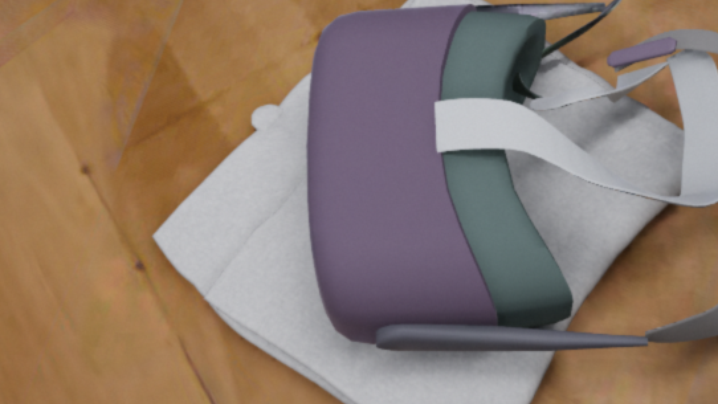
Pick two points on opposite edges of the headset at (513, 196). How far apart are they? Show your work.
Actual size ≈ 16.8 cm
Edge pixels: (513, 3), (513, 350)
Size in the image = 350 - 3 = 347 px
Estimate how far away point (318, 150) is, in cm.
55.7
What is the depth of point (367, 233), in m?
0.530
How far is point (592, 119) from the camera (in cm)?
62.4
